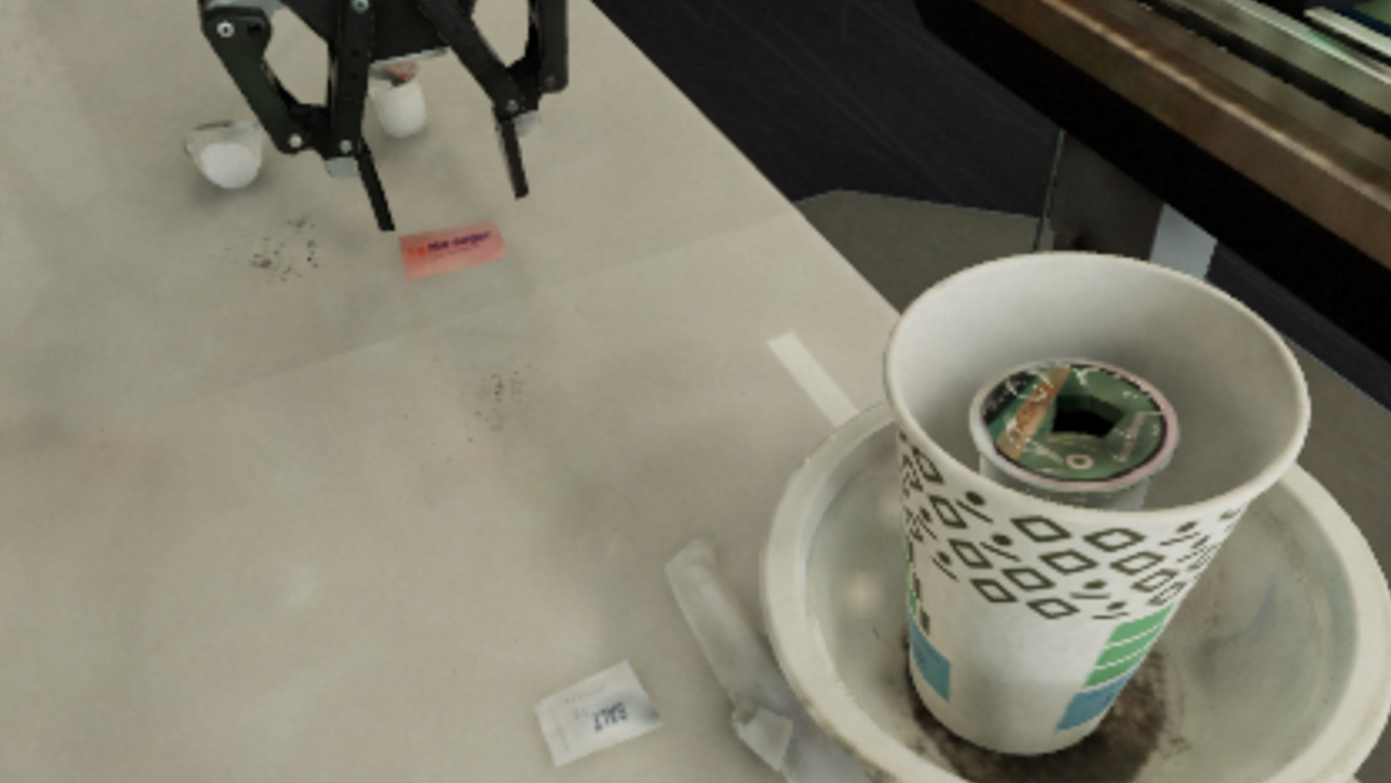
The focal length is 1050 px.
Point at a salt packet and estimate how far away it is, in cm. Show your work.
Location: (610, 714)
Opposite edges: (545, 741), (644, 692)
Apparent span = sqrt((644 - 545)^2 + (741 - 692)^2) = 110 px
Actual span ≈ 3.3 cm
Distance = focal length * actual span / apparent span = 1050 * 3.3 / 110 = 31.5 cm
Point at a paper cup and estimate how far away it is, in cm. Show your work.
Location: (1034, 677)
Opposite edges: (909, 639), (1182, 274)
Apparent span = sqrt((1182 - 909)^2 + (639 - 274)^2) = 456 px
Actual span ≈ 11.2 cm
Distance = focal length * actual span / apparent span = 1050 * 11.2 / 456 = 25.8 cm
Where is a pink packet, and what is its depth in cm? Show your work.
Location: (476, 249)
Opposite edges: (401, 259), (504, 238)
Apparent span = sqrt((504 - 401)^2 + (259 - 238)^2) = 105 px
Actual span ≈ 4.8 cm
Distance = focal length * actual span / apparent span = 1050 * 4.8 / 105 = 48.0 cm
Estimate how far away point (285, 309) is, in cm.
46.8
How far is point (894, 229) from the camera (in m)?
2.011
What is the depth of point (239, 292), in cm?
47.9
